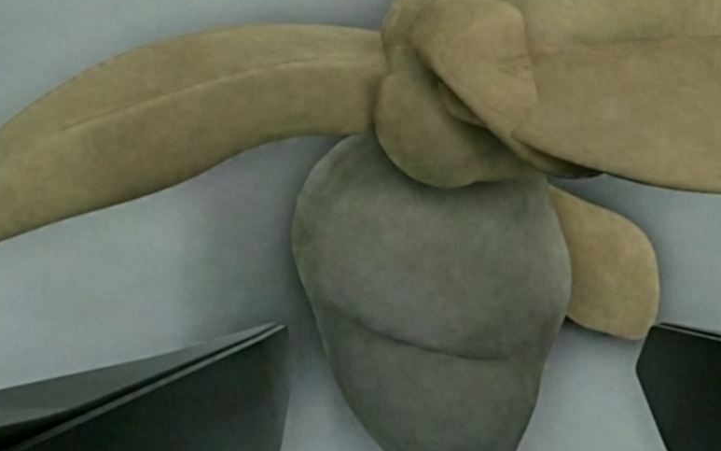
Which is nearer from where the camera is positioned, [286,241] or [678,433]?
[678,433]

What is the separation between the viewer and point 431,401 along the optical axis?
3.47 inches

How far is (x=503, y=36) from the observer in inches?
2.74

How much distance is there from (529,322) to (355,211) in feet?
0.101

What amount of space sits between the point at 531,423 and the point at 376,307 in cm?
5.9

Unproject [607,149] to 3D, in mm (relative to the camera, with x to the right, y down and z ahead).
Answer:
(28, -9, 66)

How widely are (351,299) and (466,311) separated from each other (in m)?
0.017

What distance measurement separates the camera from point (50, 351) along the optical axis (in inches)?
4.85

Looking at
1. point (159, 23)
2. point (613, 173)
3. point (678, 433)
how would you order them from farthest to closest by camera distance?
point (159, 23), point (678, 433), point (613, 173)

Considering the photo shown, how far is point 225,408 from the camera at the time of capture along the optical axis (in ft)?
0.218

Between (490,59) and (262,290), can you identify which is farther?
(262,290)

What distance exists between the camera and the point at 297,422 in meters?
0.125

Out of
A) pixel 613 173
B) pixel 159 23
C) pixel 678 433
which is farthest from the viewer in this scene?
pixel 159 23

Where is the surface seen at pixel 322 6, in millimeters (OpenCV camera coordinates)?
(-8, -44, 122)

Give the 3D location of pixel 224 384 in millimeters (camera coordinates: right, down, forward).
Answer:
(-14, 17, 66)

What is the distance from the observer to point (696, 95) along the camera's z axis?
67mm

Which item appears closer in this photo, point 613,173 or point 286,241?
point 613,173

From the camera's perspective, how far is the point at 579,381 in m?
0.127

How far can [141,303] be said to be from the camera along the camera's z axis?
0.404ft

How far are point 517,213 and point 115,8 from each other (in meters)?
0.088

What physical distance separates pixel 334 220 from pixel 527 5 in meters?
0.041

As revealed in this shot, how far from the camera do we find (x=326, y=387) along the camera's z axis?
0.411ft
